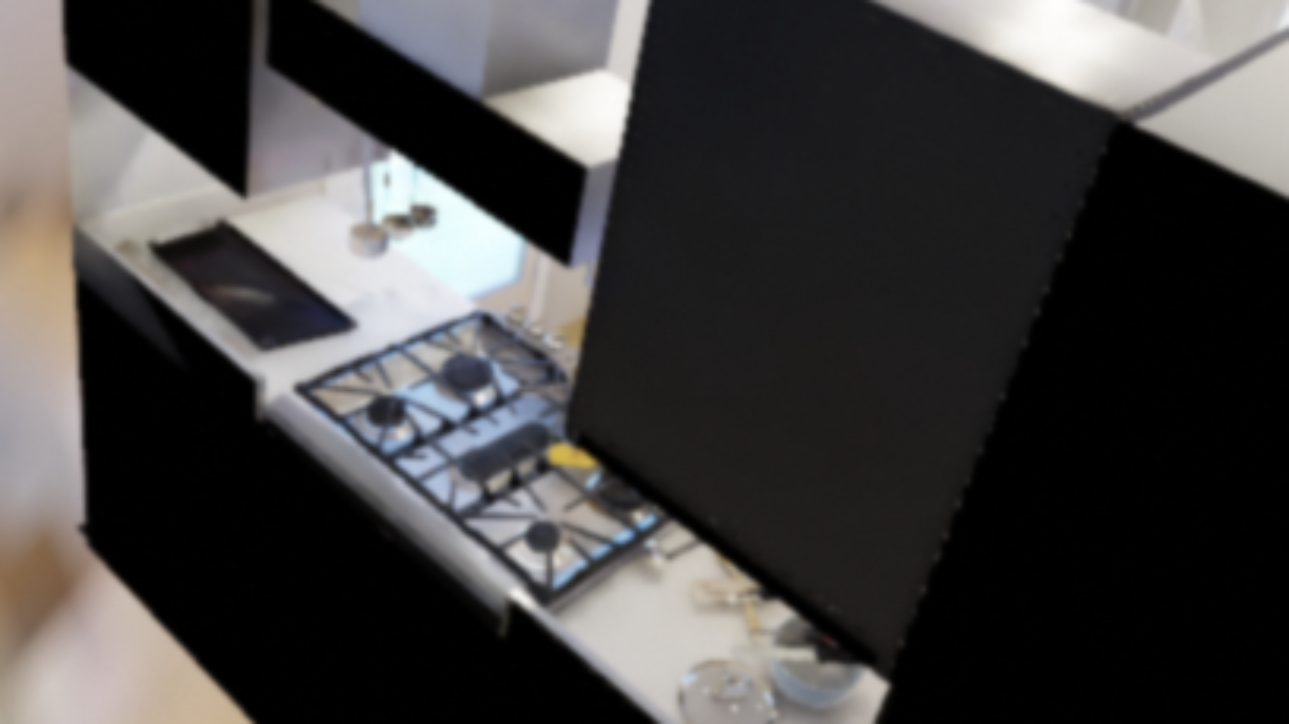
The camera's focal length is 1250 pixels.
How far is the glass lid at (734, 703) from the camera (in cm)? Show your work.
Real size ≈ 17.5 cm
Edge pixels: (680, 703), (776, 703)
Apparent size = 776 - 680 = 96 px
Depth = focal length * real size / apparent size = 1250 * 17.5 / 96 = 227.9 cm
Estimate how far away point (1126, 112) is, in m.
1.301
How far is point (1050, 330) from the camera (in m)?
1.402
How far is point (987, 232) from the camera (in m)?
1.412
